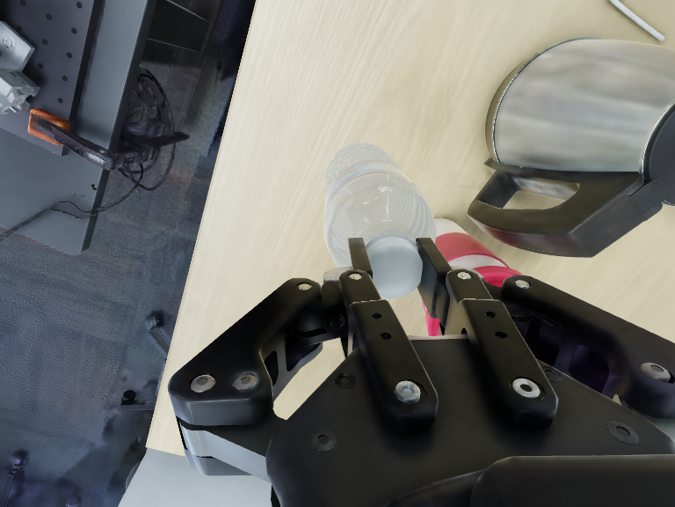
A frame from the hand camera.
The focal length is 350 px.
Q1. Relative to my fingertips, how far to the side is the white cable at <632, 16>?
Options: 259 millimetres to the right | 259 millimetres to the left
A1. 259 millimetres to the right

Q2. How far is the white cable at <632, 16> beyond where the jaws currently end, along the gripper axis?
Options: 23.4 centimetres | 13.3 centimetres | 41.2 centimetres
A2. 23.4 centimetres

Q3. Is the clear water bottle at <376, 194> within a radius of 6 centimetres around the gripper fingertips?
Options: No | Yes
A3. Yes

